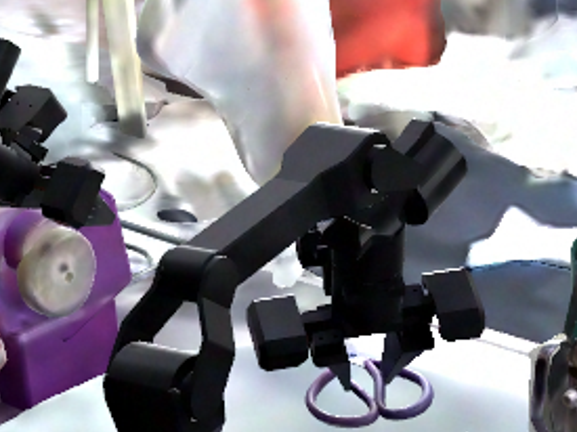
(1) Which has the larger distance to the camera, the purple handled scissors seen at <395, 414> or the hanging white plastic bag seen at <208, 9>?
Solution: The hanging white plastic bag, by depth.
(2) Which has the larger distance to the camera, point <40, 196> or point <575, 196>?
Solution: Point <575, 196>, by depth.
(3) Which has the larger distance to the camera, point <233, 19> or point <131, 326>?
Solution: Point <233, 19>, by depth.
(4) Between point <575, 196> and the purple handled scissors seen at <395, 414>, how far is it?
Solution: About 3.5 feet apart.
